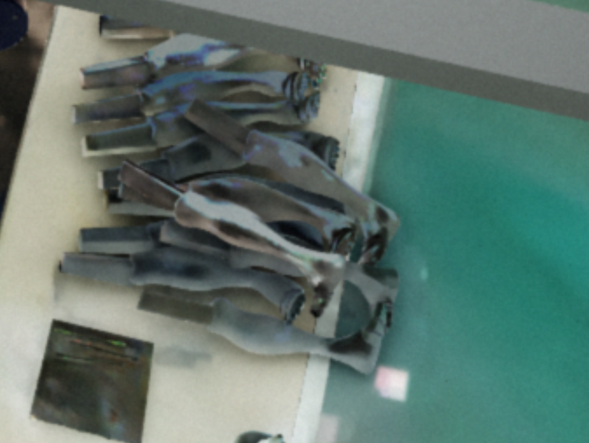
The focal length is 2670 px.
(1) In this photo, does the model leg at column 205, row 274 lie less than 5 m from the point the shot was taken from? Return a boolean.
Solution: True
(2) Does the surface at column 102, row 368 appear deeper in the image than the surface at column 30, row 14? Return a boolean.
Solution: False
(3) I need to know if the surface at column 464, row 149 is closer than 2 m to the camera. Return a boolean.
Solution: False
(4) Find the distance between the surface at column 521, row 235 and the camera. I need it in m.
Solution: 2.89
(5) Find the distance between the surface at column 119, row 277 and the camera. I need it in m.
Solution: 2.77
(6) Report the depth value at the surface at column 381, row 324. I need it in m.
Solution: 2.77
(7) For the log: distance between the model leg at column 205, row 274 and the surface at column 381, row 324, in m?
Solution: 0.19
